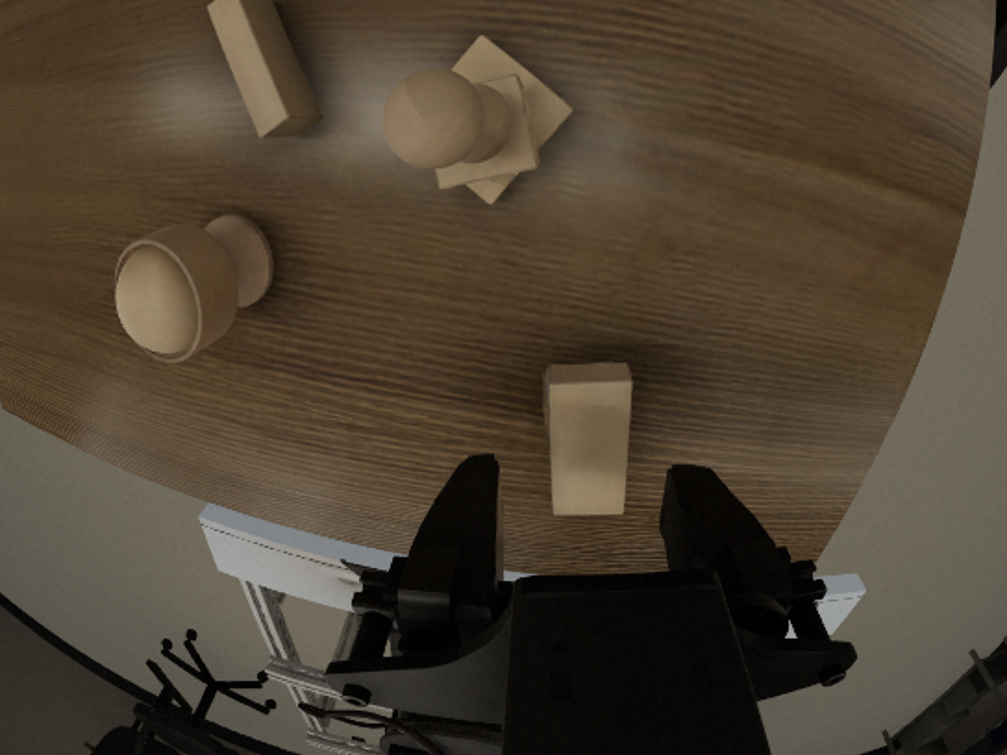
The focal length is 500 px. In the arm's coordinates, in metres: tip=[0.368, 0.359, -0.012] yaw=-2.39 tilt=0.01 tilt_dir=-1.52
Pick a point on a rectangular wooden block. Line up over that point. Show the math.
Rectangular wooden block: at (595, 433)
Spot straight below the gripper: (577, 415)
Gap right in the image ≈ 0.006 m
Gap up in the image ≈ -0.008 m
Image right, in the arm's axes = (cos(yaw), sin(yaw)) = (cos(-2.39), sin(-2.39)) = (-0.731, -0.683)
Image up, in the arm's axes = (-sin(yaw), cos(yaw)) = (0.683, -0.731)
Move = gap right · image right + gap up · image up = 0.006 · (-0.731, -0.683) + (-0.008) · (0.683, -0.731) = (-0.010, 0.002) m
New position = tip + move = (0.368, 0.359) + (-0.010, 0.002) = (0.358, 0.361) m
Distance to move = √((-0.010)² + 0.002²) = 0.010 m
Already lined up (within 0.02 m)? 0.010 < 0.02, so yes
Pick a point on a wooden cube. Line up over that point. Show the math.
Wooden cube: at (522, 150)
Spot straight below the gripper: (577, 415)
Gap right in the image ≈ -0.018 m
Gap up in the image ≈ 0.086 m
Image right, in the arm's axes = (cos(yaw), sin(yaw)) = (cos(-2.39), sin(-2.39)) = (-0.731, -0.683)
Image up, in the arm's axes = (-sin(yaw), cos(yaw)) = (0.683, -0.731)
Move = gap right · image right + gap up · image up = -0.018 · (-0.731, -0.683) + 0.086 · (0.683, -0.731) = (0.072, -0.051) m
New position = tip + move = (0.368, 0.359) + (0.072, -0.051) = (0.440, 0.308) m
Distance to move = √(0.072² + (-0.051)²) = 0.088 m
Already lined up (within 0.02 m)? 0.088 ≥ 0.02, so no
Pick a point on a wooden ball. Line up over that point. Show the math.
Wooden ball: at (149, 315)
Spot straight below the gripper: (577, 415)
Gap right in the image ≈ -0.142 m
Gap up in the image ≈ 0.046 m
Image right, in the arm's axes = (cos(yaw), sin(yaw)) = (cos(-2.39), sin(-2.39)) = (-0.731, -0.683)
Image up, in the arm's axes = (-sin(yaw), cos(yaw)) = (0.683, -0.731)
Move = gap right · image right + gap up · image up = -0.142 · (-0.731, -0.683) + 0.046 · (0.683, -0.731) = (0.135, 0.063) m
New position = tip + move = (0.368, 0.359) + (0.135, 0.063) = (0.503, 0.422) m
Distance to move = √(0.135² + 0.063²) = 0.149 m
Already lined up (within 0.02 m)? 0.149 ≥ 0.02, so no
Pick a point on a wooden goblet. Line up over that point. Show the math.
Wooden goblet: at (215, 254)
Spot straight below the gripper: (577, 415)
Gap right in the image ≈ -0.129 m
Gap up in the image ≈ 0.059 m
Image right, in the arm's axes = (cos(yaw), sin(yaw)) = (cos(-2.39), sin(-2.39)) = (-0.731, -0.683)
Image up, in the arm's axes = (-sin(yaw), cos(yaw)) = (0.683, -0.731)
Move = gap right · image right + gap up · image up = -0.129 · (-0.731, -0.683) + 0.059 · (0.683, -0.731) = (0.135, 0.045) m
New position = tip + move = (0.368, 0.359) + (0.135, 0.045) = (0.503, 0.404) m
Distance to move = √(0.135² + 0.045²) = 0.142 m
Already lined up (within 0.02 m)? 0.142 ≥ 0.02, so no
